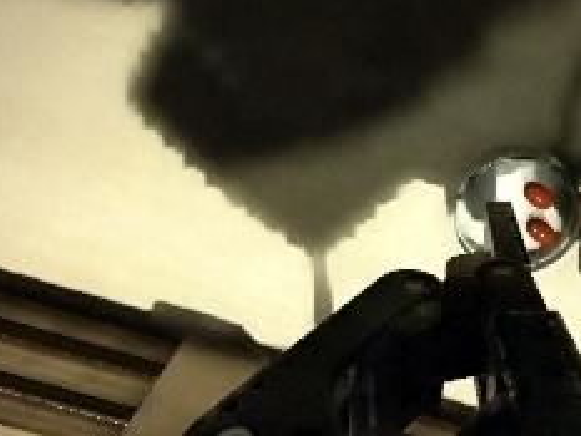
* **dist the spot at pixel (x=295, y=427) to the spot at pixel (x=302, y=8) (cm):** 12
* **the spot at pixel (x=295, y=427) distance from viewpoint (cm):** 9
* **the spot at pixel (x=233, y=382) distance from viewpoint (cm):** 21
